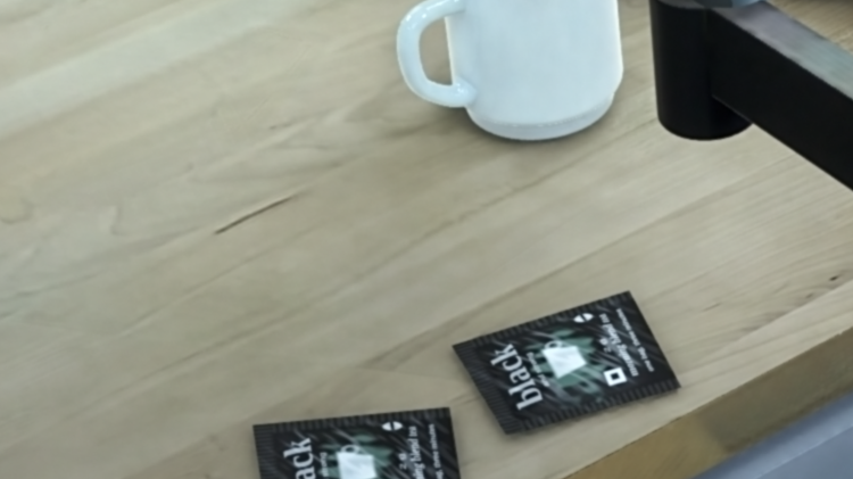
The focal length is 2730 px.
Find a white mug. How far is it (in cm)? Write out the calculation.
Location: (523, 89)
Opposite edges: (400, 25), (617, 9)
Span in the image = √((617 - 400)² + (25 - 9)²) = 218 px
Real span ≈ 9.9 cm
Distance from the camera = focal length × real span / span in the image = 2730 × 9.9 / 218 = 124.0 cm
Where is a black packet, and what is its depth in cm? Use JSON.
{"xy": [421, 477], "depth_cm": 103.1}
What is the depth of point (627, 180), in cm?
118.8
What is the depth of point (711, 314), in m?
1.101
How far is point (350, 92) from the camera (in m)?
1.276
